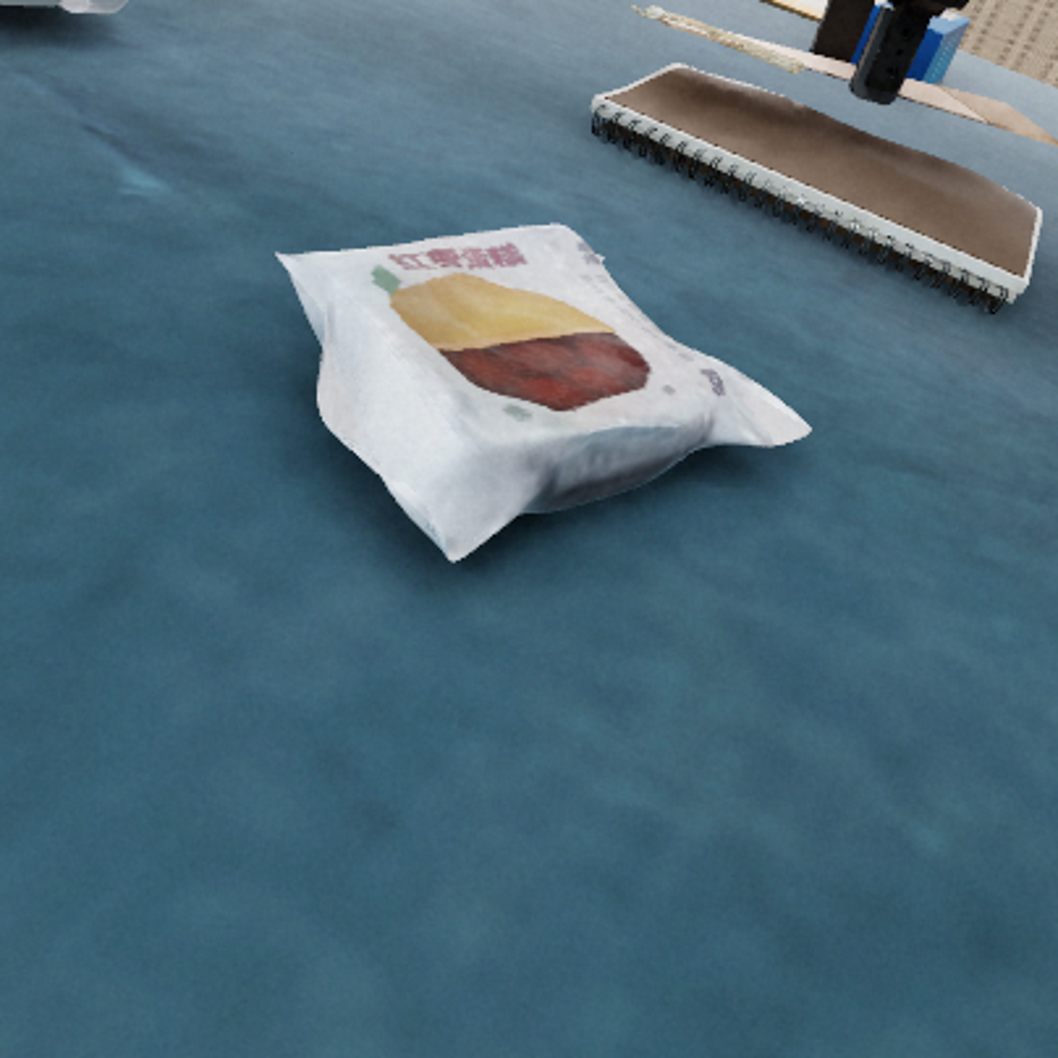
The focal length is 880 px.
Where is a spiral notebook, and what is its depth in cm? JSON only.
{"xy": [930, 216], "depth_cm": 39.3}
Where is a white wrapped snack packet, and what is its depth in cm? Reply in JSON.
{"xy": [525, 394], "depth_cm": 18.0}
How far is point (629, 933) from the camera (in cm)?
12.7
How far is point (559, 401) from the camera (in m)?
0.183
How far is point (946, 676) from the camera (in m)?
0.189
